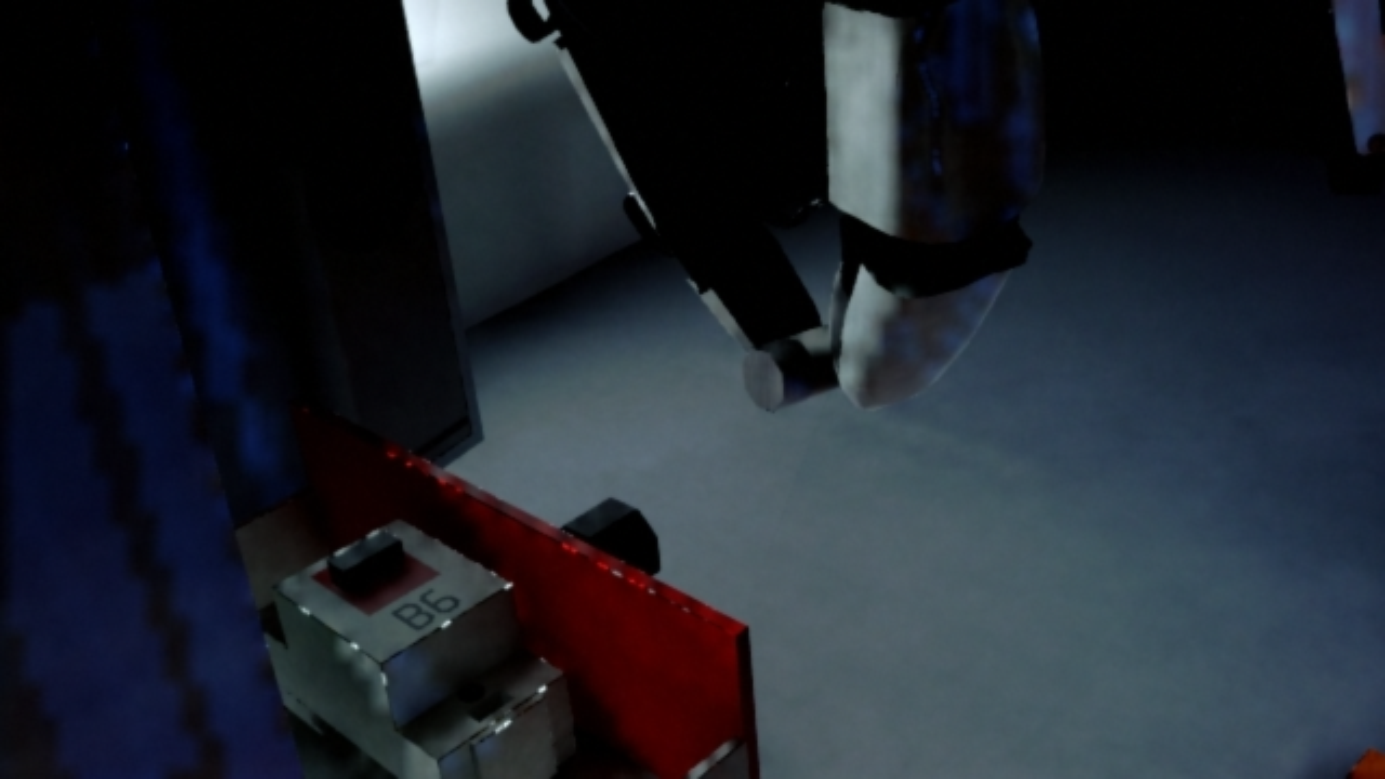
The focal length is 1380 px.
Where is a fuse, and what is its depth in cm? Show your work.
Position in the image: (790, 371)
Edge pixels: (780, 338), (801, 402)
Apparent span = sqrt((801 - 780)^2 + (402 - 338)^2) = 67 px
Actual span ≈ 1.5 cm
Distance = focal length * actual span / apparent span = 1380 * 1.5 / 67 = 30.9 cm
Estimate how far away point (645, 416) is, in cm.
54.3
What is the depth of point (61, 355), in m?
0.119
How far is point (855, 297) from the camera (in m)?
0.271
